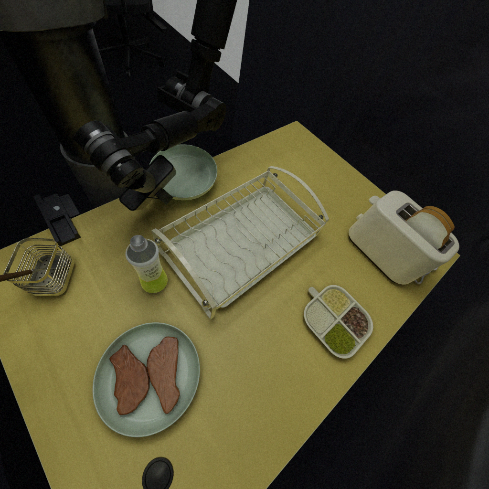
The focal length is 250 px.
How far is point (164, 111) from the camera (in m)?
2.12
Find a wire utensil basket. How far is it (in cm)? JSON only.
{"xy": [37, 281], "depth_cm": 50.2}
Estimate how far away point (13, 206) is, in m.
1.48
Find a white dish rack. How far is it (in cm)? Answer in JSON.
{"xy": [173, 250], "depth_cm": 53.8}
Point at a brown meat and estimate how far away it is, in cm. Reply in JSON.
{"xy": [134, 377], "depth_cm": 51.1}
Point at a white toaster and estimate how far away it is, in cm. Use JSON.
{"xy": [416, 260], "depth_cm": 64.0}
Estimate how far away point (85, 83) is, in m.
0.52
